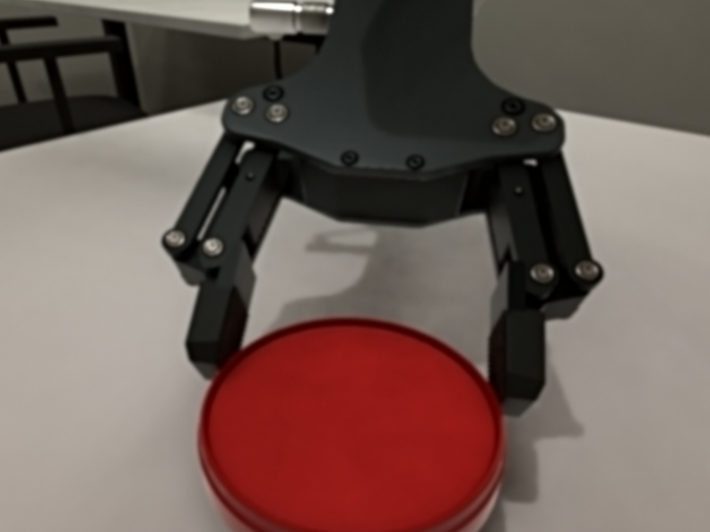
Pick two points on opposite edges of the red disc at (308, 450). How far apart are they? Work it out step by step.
Real size ≈ 5.9 cm
Edges: (198, 450), (506, 450)
Size in pixels = 506 − 198 = 308 px
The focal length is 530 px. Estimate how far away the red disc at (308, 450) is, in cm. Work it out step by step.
Depth = focal length × real size ÷ size in pixels = 530 × 5.9 ÷ 308 = 10.2 cm
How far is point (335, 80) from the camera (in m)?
0.148
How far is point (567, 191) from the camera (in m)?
0.130
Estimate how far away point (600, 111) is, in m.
1.334
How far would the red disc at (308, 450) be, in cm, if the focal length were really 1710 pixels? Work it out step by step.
Depth = focal length × real size ÷ size in pixels = 1710 × 5.9 ÷ 308 = 32.8 cm
